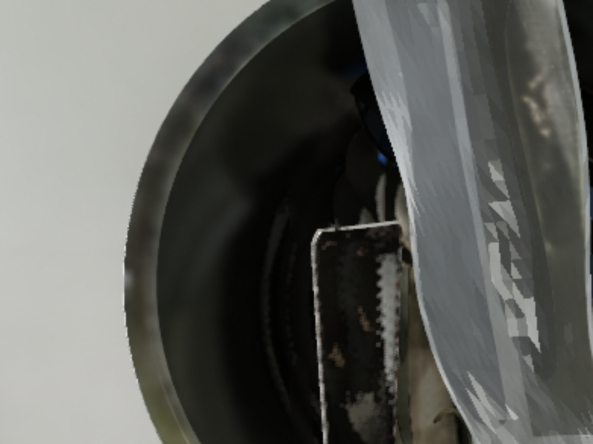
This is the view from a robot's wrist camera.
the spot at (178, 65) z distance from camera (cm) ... 45.6
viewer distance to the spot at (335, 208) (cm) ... 42.4
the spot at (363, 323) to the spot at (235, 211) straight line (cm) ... 22.2
